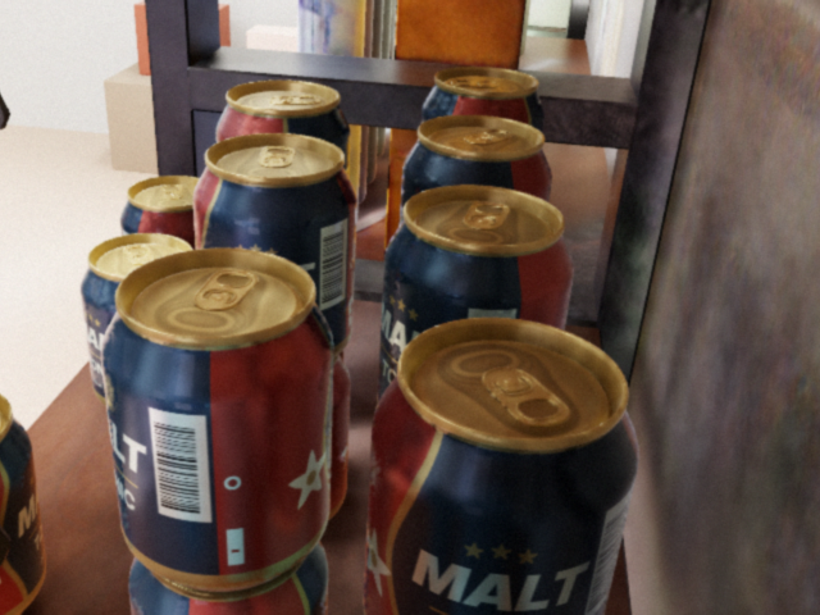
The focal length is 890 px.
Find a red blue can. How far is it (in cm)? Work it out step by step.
Location: (525, 436)
Opposite edges: (370, 462), (636, 476)
Apparent span = √((636 − 370)² + (476 − 462)²) = 266 px
Real span ≈ 6.1 cm
Depth = focal length × real span / apparent span = 890 × 6.1 / 266 = 20.4 cm
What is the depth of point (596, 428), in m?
0.19
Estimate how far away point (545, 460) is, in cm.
19.0
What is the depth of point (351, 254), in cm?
35.4
